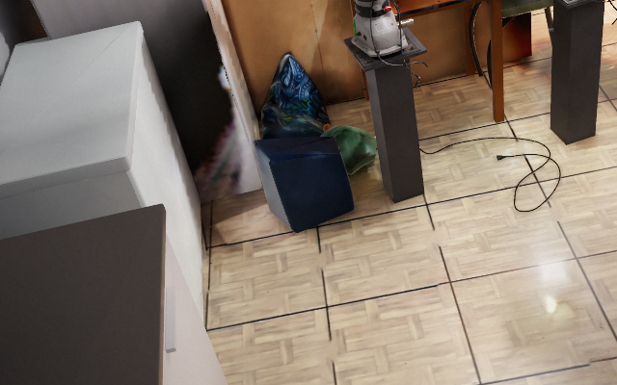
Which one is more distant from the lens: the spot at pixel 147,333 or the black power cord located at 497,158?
The black power cord located at 497,158.
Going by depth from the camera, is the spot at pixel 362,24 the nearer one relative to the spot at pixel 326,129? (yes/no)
Yes.
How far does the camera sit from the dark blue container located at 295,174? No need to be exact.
3.0 metres.
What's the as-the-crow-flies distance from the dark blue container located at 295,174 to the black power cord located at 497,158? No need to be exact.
0.9 metres.
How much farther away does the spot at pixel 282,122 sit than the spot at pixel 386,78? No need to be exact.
0.7 metres.
